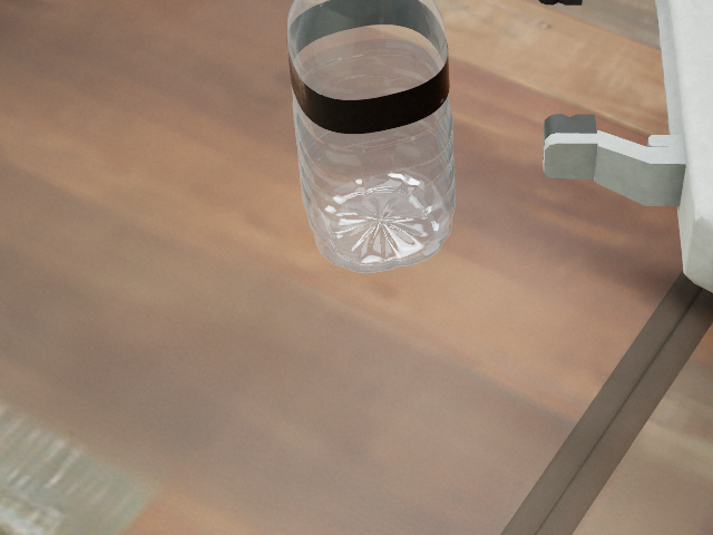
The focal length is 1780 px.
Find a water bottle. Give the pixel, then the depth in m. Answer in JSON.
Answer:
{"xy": [388, 118], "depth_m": 0.642}

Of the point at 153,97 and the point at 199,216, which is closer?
the point at 199,216

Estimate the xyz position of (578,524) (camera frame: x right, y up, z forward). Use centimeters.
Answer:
(7.8, -9.0, 62.6)

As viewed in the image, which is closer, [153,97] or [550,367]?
[550,367]

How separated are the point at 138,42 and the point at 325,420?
234 millimetres

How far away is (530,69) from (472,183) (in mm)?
74

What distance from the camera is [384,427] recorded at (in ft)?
2.161

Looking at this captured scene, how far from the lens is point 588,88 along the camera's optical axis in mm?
773

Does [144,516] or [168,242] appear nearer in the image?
[144,516]

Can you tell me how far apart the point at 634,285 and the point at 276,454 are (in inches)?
6.19

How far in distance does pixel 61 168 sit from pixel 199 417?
0.493 ft

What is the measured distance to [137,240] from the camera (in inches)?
28.71

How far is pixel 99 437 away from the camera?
0.663 m

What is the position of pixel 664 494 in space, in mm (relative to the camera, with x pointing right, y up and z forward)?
(109, -81, 632)

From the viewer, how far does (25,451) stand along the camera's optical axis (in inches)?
26.03

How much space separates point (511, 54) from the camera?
0.791m

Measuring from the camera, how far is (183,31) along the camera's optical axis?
814mm

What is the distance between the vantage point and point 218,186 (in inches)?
29.40
